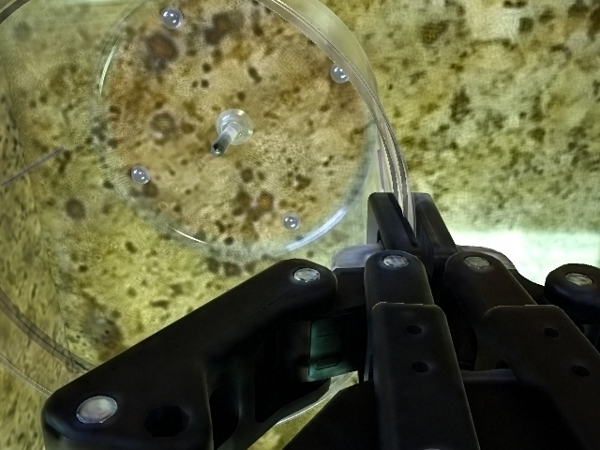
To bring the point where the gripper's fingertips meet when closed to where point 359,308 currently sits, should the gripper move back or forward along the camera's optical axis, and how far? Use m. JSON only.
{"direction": "back", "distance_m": 0.051}

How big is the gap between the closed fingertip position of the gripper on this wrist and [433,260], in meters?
0.04

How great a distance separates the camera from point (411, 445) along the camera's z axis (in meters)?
0.07

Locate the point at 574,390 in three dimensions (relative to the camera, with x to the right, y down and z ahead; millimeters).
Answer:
(37, 22, 83)

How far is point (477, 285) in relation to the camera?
0.12 m

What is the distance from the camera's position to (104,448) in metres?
0.08

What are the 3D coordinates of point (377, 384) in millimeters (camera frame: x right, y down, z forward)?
(11, 22, 86)

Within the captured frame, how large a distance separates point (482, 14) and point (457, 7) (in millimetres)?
11

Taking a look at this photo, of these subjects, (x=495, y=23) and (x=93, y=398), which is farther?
(x=495, y=23)

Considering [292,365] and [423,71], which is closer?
[292,365]

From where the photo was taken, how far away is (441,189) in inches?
11.66

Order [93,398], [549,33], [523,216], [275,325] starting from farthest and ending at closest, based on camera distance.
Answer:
[523,216] → [549,33] → [275,325] → [93,398]

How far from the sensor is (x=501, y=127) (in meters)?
0.28

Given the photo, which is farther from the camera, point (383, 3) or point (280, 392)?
point (383, 3)

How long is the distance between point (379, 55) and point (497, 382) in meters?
0.20

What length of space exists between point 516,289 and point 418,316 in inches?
1.07

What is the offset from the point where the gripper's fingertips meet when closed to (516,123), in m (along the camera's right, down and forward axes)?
(0.071, -0.046, 0.110)

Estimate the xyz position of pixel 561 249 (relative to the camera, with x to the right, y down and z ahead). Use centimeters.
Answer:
(12.8, 1.2, 30.3)

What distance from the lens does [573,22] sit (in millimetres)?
259

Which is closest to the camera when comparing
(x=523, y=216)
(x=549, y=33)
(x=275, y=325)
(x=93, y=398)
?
(x=93, y=398)

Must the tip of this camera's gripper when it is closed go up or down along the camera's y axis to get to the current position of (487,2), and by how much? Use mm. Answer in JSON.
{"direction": "up", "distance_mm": 94}

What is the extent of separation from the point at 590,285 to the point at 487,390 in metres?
0.04

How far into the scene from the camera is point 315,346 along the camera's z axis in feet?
0.39

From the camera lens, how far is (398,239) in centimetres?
13.7

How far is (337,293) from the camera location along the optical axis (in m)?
0.12
